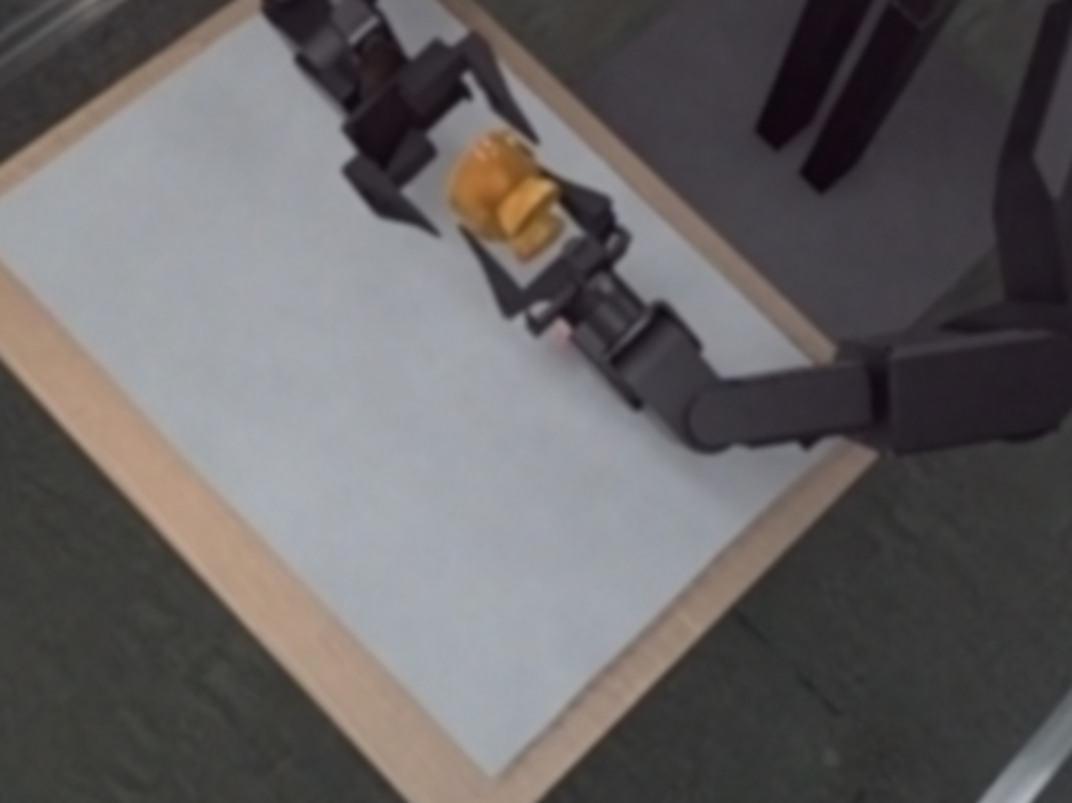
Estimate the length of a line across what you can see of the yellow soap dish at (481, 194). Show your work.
Physical span ≈ 6.8 cm
Edges: (473, 234), (539, 168)
Span in the image = √((539 - 473)² + (234 - 168)²) = 93 px
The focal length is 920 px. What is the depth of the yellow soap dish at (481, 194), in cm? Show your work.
Distance = focal length · physical span / span in the image = 920 · 6.8 / 93 = 67.3 cm
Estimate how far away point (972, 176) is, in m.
1.400
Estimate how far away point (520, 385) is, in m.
0.883
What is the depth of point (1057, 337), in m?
0.714
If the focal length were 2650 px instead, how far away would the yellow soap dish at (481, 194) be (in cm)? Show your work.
Distance = focal length · physical span / span in the image = 2650 · 6.8 / 93 = 193.8 cm
